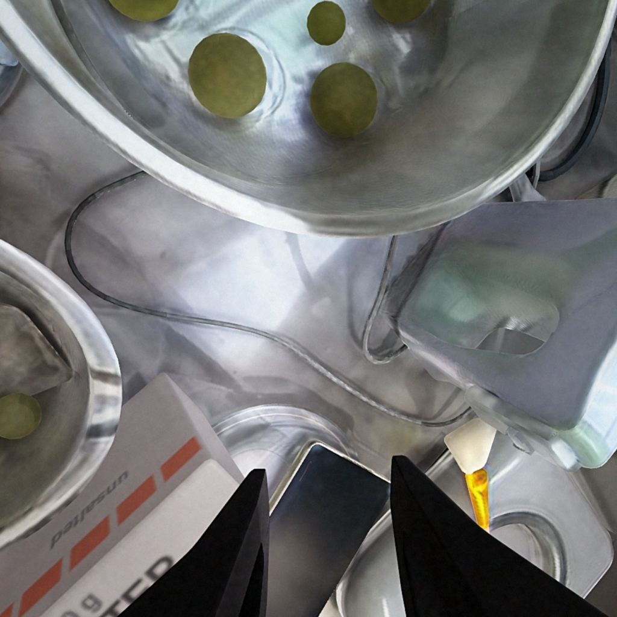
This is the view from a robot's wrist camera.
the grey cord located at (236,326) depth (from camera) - 33.1cm
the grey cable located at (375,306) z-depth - 34.9cm
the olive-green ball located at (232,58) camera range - 22.1cm
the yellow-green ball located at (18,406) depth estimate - 21.3cm
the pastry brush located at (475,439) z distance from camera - 36.2cm
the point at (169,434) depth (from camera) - 23.3cm
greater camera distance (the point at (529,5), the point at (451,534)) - The point at (529,5)
